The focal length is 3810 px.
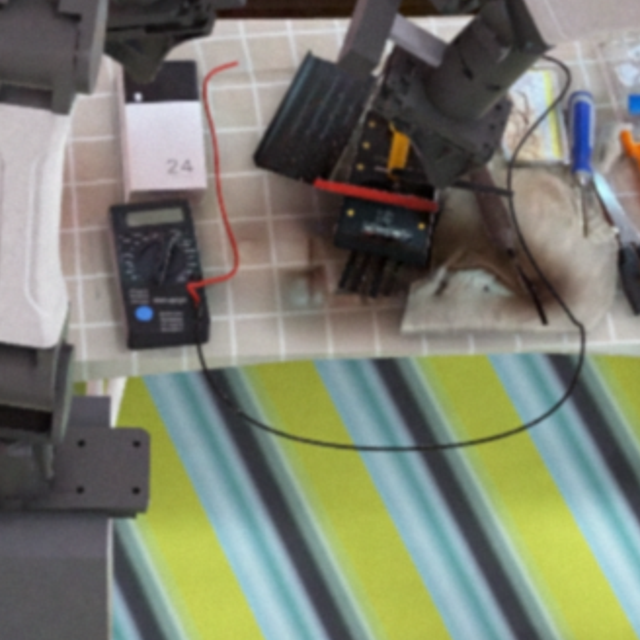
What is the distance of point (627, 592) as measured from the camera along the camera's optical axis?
3.080 meters

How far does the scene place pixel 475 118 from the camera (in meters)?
2.876

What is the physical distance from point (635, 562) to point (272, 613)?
11.77 inches

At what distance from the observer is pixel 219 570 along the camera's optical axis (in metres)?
3.076

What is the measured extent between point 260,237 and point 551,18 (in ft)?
1.308

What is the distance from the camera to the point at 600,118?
309.0cm

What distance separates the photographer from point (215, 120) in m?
3.073

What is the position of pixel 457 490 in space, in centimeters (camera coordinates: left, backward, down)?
(-11.3, -313.1, 14.0)

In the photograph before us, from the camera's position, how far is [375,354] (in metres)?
2.951

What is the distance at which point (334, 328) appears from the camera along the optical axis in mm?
2956

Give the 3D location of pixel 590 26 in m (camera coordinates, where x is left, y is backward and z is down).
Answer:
(-0.190, -2.678, -0.207)

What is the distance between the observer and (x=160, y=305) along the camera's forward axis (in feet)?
9.626

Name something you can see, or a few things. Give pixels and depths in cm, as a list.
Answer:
- black ribbed cover [305, 118]: 307.4 cm
- black multimeter [153, 281]: 294.1 cm
- black circuit board [369, 221]: 299.5 cm

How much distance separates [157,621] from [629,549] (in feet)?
1.277

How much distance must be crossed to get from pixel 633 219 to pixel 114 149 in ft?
1.372
